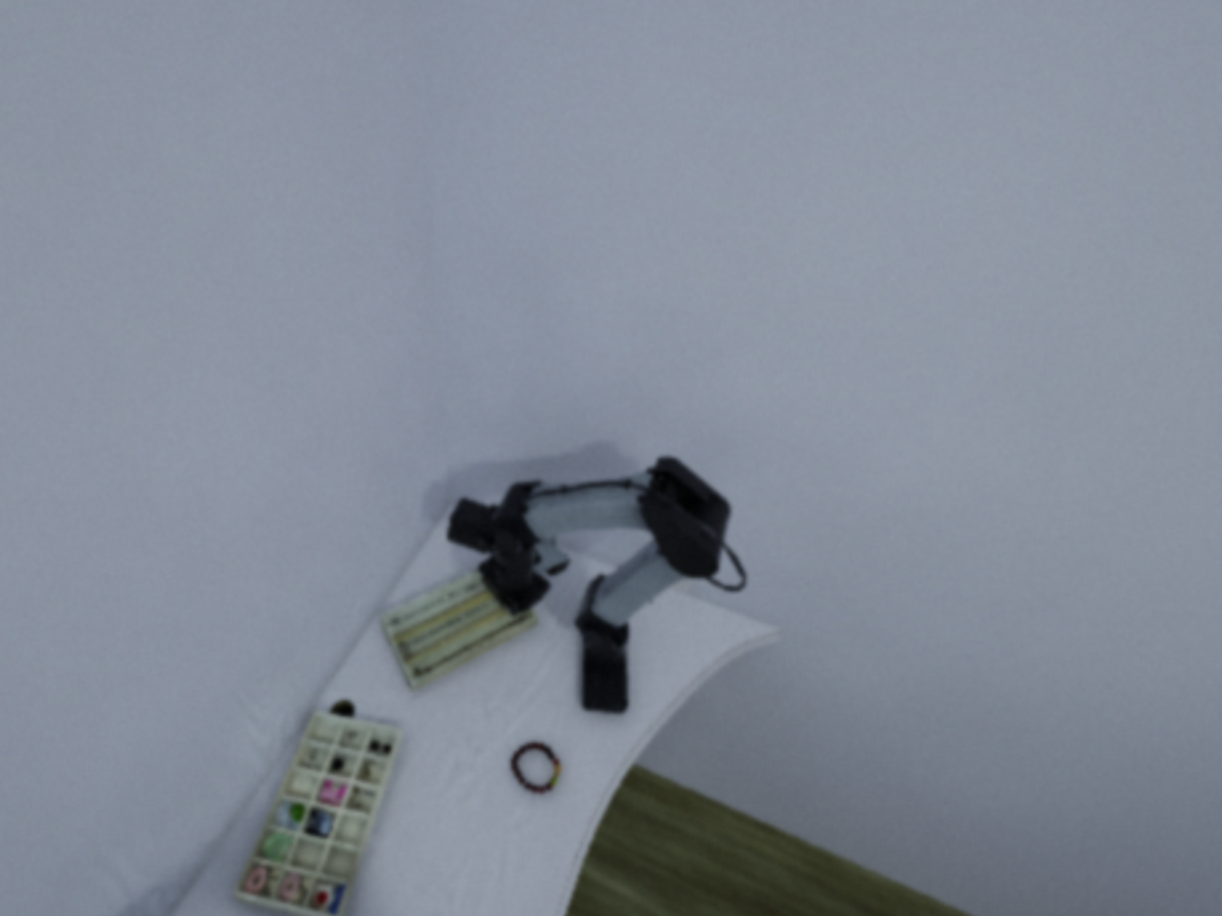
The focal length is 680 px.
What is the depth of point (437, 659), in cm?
108.1
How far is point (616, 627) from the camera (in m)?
0.978
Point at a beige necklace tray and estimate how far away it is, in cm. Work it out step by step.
Location: (411, 629)
Opposite edges: (440, 585), (476, 657)
Apparent size = sqrt((476 - 440)**2 + (657 - 585)**2) = 80 px
Actual size ~ 14.0 cm
Depth = focal length * actual size / apparent size = 680 * 14.0 / 80 = 119.0 cm
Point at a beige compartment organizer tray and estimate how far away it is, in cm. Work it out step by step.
Location: (347, 826)
Opposite edges: (274, 799), (372, 831)
Apparent size = sqrt((372 - 274)**2 + (831 - 799)**2) = 103 px
Actual size ~ 14.1 cm
Depth = focal length * actual size / apparent size = 680 * 14.1 / 103 = 93.1 cm
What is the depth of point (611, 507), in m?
0.826
